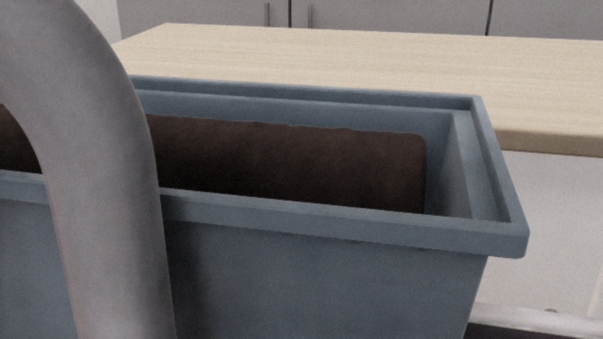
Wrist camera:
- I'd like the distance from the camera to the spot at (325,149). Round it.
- 0.18 metres
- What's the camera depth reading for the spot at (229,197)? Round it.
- 0.13 metres
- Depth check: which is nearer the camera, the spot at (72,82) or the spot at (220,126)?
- The spot at (72,82)
